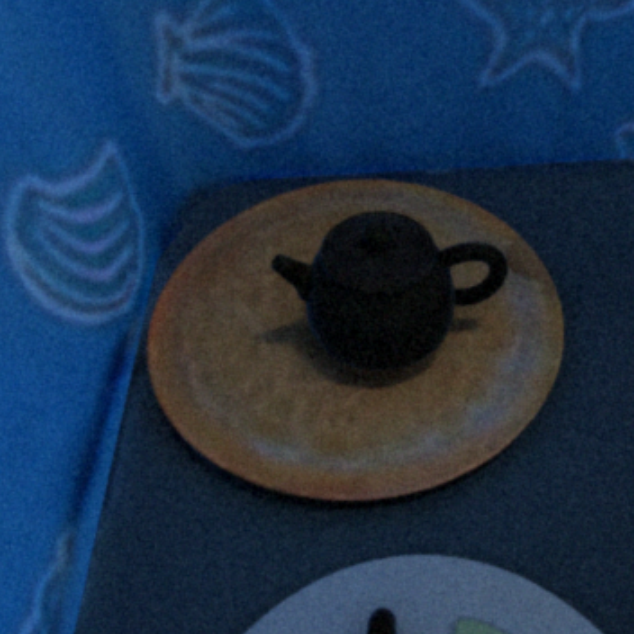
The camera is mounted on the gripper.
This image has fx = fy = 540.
Of the two, the spot at pixel 416,290 and the spot at pixel 507,305, the one nearest the camera is the spot at pixel 416,290.
Between the spot at pixel 461,571 and the spot at pixel 371,434, the lens is nearest to the spot at pixel 461,571.
Between the spot at pixel 416,571 and the spot at pixel 193,445, the greater distance from the camera belongs to the spot at pixel 193,445.
The vector from the spot at pixel 416,290 to the spot at pixel 461,571 has a length of 12 centimeters.
Measured point to point, the spot at pixel 416,571 and the spot at pixel 512,343 are 13 centimeters apart.
